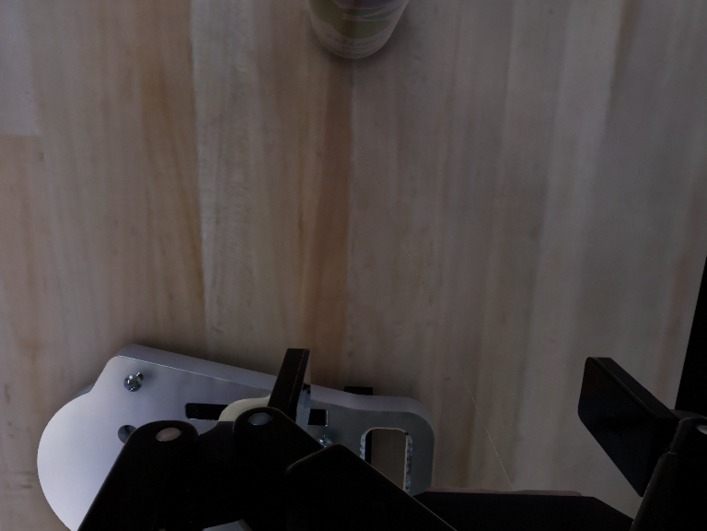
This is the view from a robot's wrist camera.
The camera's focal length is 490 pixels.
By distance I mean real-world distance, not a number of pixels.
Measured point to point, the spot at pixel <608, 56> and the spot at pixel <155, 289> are thirty-four centimetres apart.
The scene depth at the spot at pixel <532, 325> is thirty-six centimetres.
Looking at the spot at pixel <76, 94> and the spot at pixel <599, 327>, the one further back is the spot at pixel <599, 327>.
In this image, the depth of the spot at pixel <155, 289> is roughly thirty-four centimetres.
